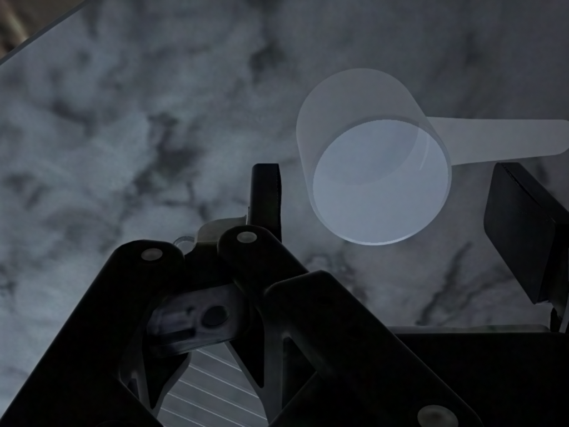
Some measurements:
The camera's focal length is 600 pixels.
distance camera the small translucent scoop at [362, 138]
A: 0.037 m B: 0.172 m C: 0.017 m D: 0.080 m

B

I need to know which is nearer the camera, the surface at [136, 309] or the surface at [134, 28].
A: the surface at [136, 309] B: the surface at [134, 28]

A

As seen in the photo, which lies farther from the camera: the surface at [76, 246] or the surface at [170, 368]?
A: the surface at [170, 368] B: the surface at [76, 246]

B

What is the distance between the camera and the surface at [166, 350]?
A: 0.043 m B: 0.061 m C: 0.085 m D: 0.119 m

D

